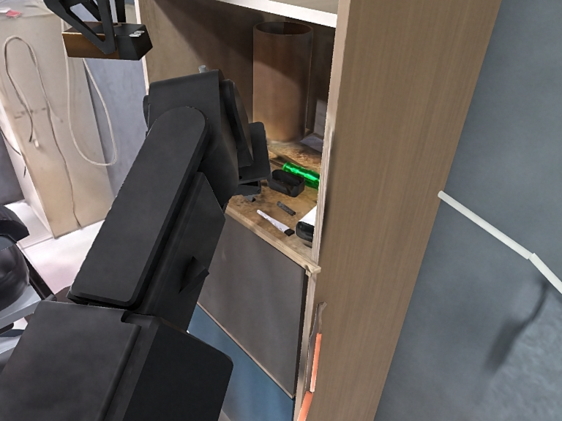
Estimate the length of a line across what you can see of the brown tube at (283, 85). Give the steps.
True size: about 22.5 cm
Endpoints: (283, 21), (283, 144)
Size in the image = 144 - 21 = 123 px
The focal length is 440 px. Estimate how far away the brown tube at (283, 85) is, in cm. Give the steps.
Distance = focal length * true size / size in the image = 440 * 22.5 / 123 = 80.5 cm
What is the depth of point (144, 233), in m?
0.26
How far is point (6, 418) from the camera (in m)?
0.22
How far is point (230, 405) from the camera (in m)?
0.98
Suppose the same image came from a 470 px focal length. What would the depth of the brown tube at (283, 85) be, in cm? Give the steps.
Distance = focal length * true size / size in the image = 470 * 22.5 / 123 = 86.0 cm
